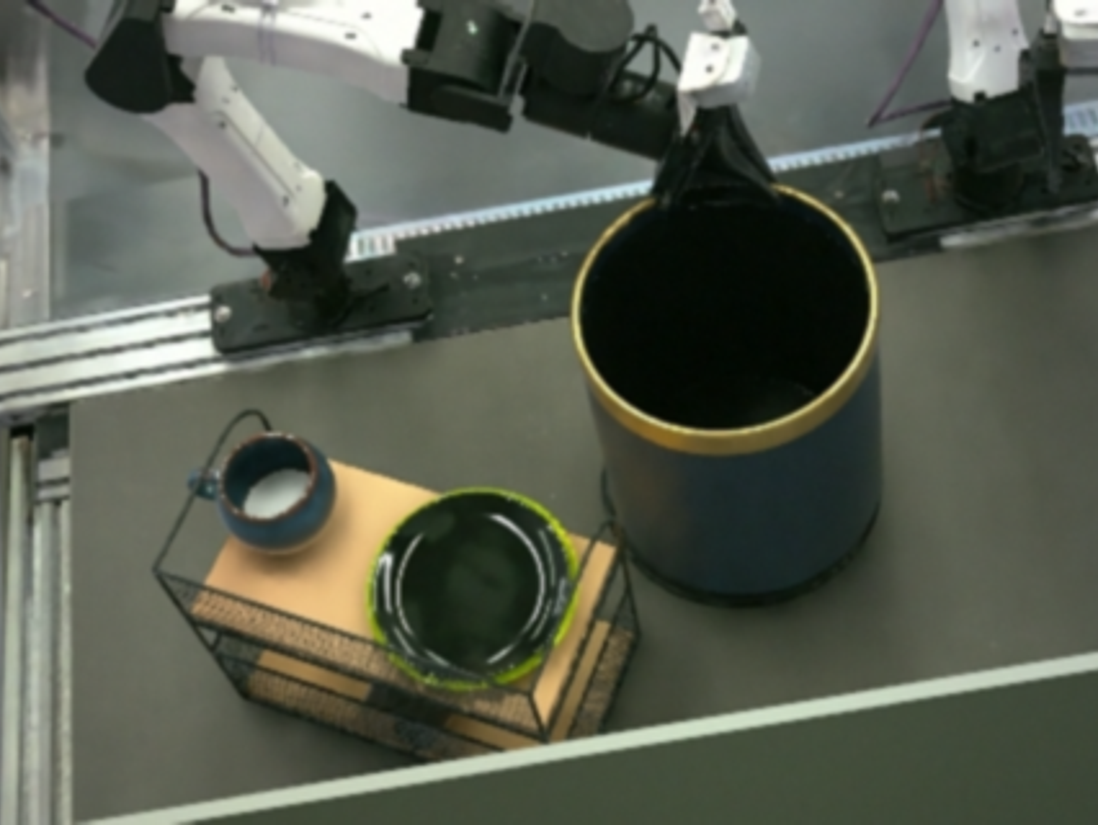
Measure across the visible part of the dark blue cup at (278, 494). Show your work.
Physical size ≈ 9.3 cm
Edge pixels: (234, 447), (318, 538)
Apparent size = √((318 − 234)² + (538 − 447)²) = 124 px
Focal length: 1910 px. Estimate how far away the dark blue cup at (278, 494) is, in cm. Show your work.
Depth = focal length × physical size ÷ apparent size = 1910 × 9.3 ÷ 124 = 143.2 cm
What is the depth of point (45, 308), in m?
1.792
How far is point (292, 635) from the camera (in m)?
1.371
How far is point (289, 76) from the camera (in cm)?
190.0
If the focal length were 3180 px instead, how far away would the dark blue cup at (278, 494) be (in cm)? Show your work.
Depth = focal length × physical size ÷ apparent size = 3180 × 9.3 ÷ 124 = 238.5 cm
